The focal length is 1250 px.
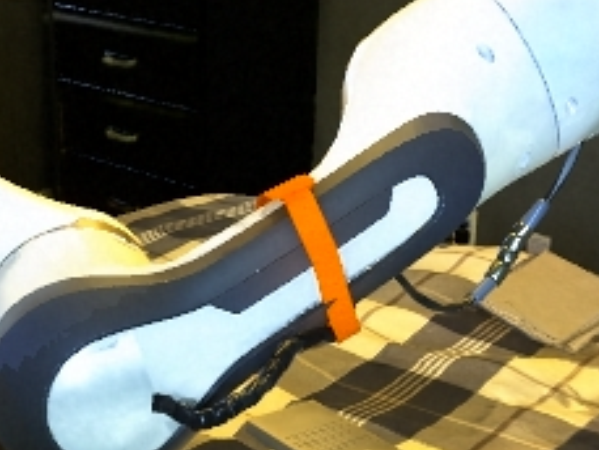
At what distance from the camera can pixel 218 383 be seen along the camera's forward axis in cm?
56.0

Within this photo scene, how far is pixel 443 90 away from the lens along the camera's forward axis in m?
0.609

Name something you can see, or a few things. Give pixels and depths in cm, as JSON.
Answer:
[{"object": "folded grey cloth", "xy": [566, 294], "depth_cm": 184.0}, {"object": "small grey box", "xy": [330, 448], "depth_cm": 142.3}]

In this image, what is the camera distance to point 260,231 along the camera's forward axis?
1.842ft

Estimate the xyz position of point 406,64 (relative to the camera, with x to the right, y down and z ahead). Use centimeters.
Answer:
(5.3, -7.9, 62.1)

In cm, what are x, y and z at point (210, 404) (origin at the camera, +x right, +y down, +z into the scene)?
(-4.0, 8.1, 56.2)

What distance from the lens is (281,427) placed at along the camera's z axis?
4.807ft

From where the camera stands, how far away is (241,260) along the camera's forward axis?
55.5cm

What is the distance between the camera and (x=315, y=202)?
0.562 m

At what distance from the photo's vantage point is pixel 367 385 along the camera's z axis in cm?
163.3

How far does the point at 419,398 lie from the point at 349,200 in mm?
1063

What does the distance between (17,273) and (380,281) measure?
0.567 feet

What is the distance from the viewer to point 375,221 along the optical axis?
1.892 ft

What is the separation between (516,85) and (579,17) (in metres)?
0.047

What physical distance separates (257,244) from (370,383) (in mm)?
1106
